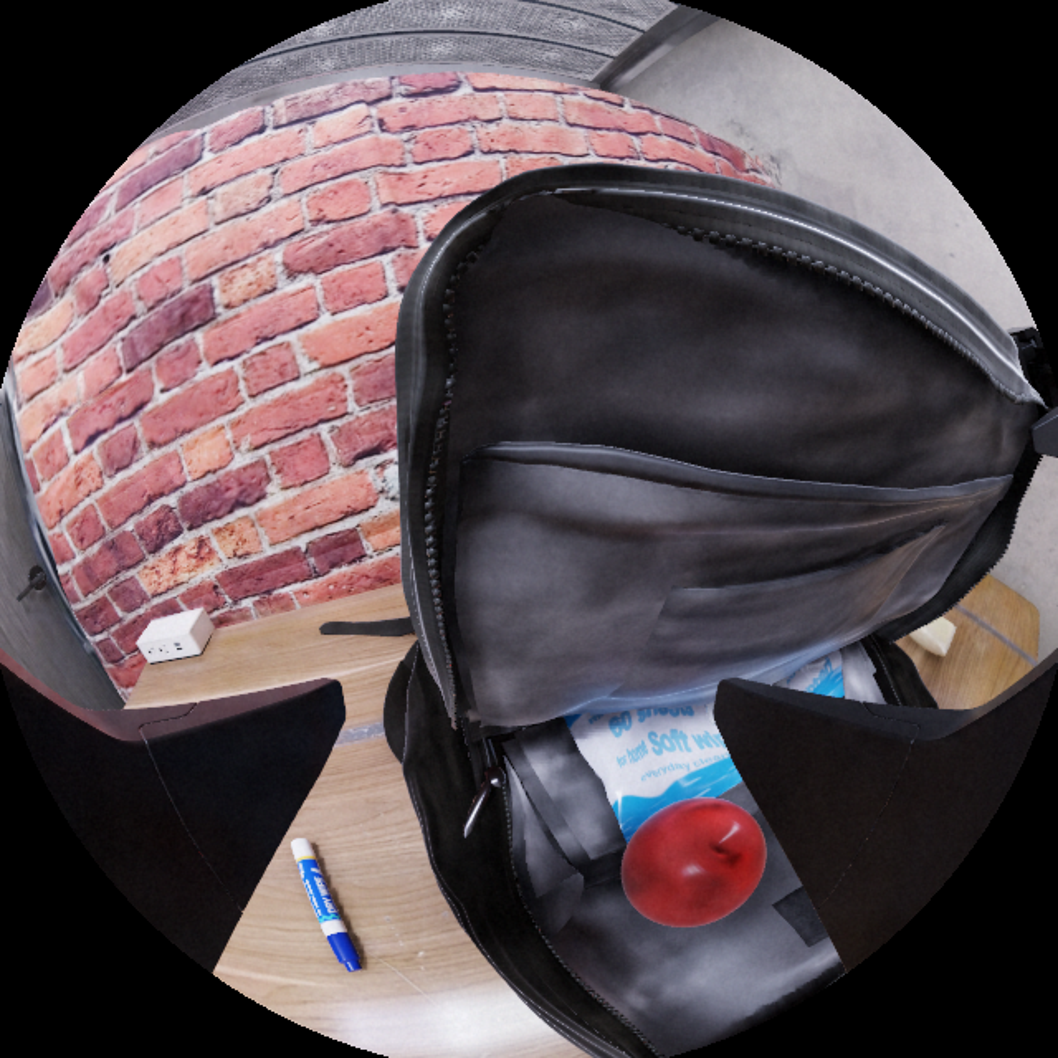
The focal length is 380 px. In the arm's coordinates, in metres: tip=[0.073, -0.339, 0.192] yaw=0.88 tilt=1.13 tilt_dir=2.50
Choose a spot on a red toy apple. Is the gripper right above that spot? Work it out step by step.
Red toy apple: pixel (714, 852)
Spot straight below the gripper: (555, 858)
Offset right in the picture ≈ 0.077 m
Offset up in the picture ≈ -0.014 m
Picture right, in the arm's axes = (cos(yaw), sin(yaw)) = (cos(0.88), sin(0.88)) = (0.637, 0.771)
Picture up, in the arm's axes = (-sin(yaw), cos(yaw)) = (-0.771, 0.637)
Move = offset right × picture right + offset up × picture up = 0.077 × (0.637, 0.771) + (-0.014) × (-0.771, 0.637) = (0.060, 0.050) m
Target = tip + move = (0.073, -0.339) + (0.060, 0.050) = (0.133, -0.289) m
Distance to move = √(0.060² + 0.050²) = 0.078 m
Lined up (within 0.02 m)? 0.078 ≥ 0.02, so no
